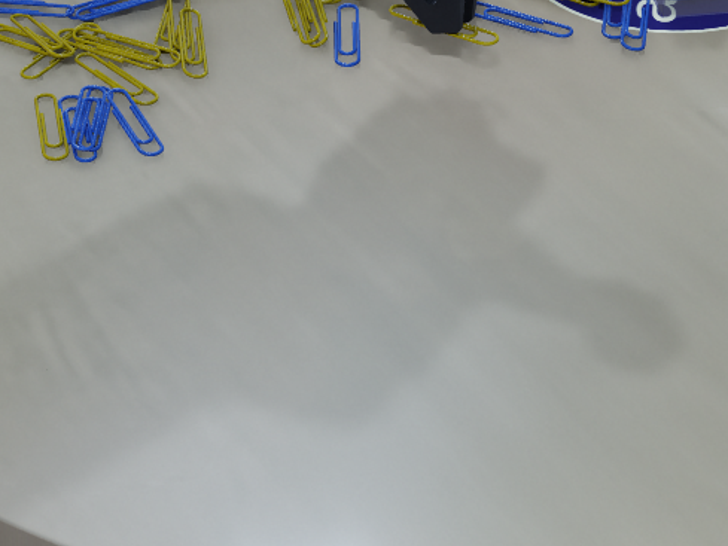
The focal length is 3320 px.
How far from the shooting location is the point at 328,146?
4.345ft

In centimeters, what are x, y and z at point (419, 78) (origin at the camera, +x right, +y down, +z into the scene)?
(2.3, -8.0, 136.7)

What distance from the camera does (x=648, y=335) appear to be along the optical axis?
121.9cm

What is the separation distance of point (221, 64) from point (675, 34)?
0.627 ft

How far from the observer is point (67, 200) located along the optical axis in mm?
1294

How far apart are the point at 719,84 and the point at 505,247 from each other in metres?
0.15

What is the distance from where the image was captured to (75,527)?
112.9 centimetres

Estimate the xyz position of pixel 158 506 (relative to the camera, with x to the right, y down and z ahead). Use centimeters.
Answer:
(-7.0, 8.0, 113.8)

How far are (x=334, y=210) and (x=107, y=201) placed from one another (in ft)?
0.29

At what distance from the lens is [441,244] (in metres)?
1.27

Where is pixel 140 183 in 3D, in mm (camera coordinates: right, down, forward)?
(-88, -35, 1303)

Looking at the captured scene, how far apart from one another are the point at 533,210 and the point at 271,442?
0.576 ft

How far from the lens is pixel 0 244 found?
1269mm

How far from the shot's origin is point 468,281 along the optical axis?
4.092 ft

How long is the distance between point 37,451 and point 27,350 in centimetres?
6.0

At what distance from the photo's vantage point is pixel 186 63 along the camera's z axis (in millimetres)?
1375

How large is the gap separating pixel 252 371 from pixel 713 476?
0.17 meters

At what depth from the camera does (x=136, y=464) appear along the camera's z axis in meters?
1.16
